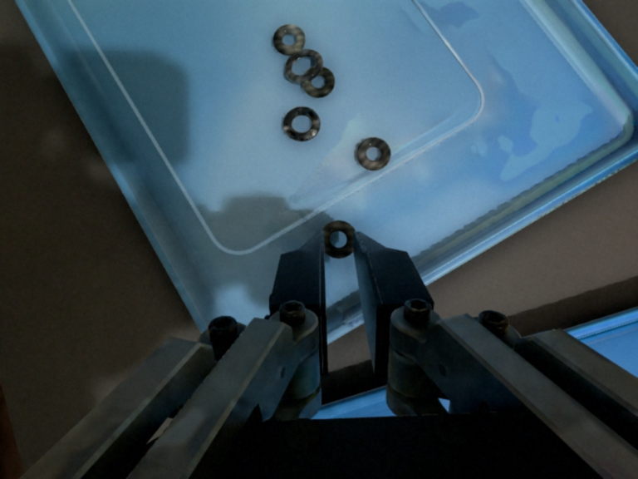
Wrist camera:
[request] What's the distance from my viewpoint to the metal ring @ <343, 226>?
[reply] ~134 millimeters.
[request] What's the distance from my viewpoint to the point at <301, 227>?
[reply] ~149 millimeters.
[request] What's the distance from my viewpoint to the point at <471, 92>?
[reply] ~155 millimeters.
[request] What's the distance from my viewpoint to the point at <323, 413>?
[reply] ~128 millimeters.
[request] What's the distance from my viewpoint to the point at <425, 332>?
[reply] ~65 millimeters.
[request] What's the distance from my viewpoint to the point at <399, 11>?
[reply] ~161 millimeters.
